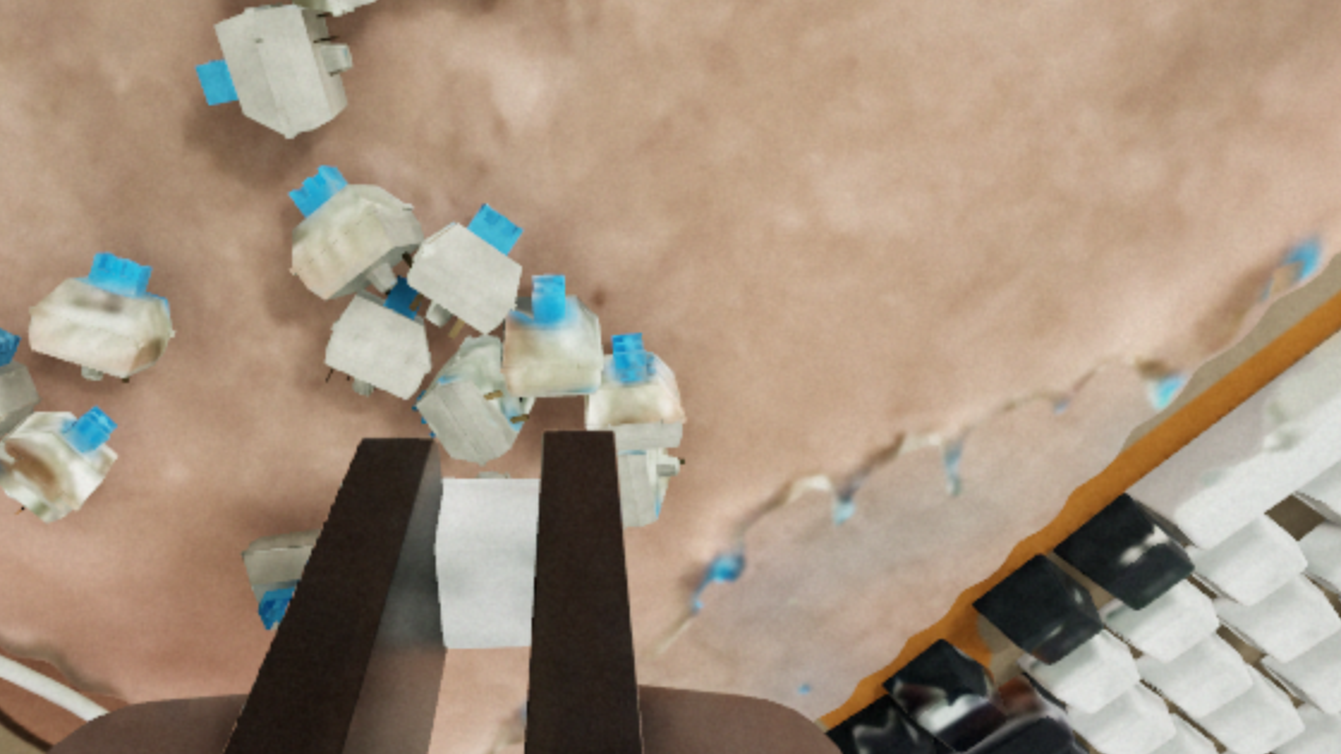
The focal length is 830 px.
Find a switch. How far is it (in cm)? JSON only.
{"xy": [489, 417], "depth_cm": 12.1}
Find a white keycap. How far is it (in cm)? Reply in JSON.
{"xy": [1296, 606], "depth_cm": 15.4}
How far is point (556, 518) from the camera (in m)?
0.064
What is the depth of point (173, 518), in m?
0.147
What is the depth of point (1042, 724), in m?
0.167
